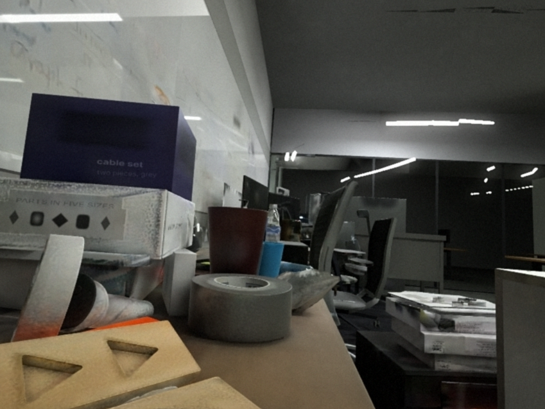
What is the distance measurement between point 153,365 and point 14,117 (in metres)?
0.677

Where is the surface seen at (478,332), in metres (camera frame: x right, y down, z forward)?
(0.587, 0.364, 0.927)

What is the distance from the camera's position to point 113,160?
35.4 centimetres

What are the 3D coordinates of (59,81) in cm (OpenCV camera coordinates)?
(-52.2, -30.0, 71.8)

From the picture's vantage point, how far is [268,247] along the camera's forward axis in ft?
1.942

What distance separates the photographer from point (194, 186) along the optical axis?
5.807 ft

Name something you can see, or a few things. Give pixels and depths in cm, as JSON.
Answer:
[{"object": "flat carton", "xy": [457, 341], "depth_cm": 88.9}, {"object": "paper sheets", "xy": [477, 304], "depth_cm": 99.1}, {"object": "duct tape roll", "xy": [253, 295], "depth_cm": 29.7}, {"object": "dark red cup", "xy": [227, 244], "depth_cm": 41.4}]

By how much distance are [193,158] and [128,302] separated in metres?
0.260

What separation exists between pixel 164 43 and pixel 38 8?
0.672 meters

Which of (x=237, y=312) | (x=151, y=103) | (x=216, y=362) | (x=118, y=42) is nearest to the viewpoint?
(x=216, y=362)

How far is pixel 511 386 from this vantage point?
1.376ft

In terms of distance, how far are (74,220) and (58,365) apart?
0.590 feet

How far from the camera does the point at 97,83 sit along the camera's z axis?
2.818 ft

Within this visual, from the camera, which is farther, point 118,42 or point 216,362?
point 118,42

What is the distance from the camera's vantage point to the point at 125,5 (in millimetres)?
963

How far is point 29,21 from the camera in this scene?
2.046 feet

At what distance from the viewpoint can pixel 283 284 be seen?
35.3 centimetres

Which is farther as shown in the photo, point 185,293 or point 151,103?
point 151,103
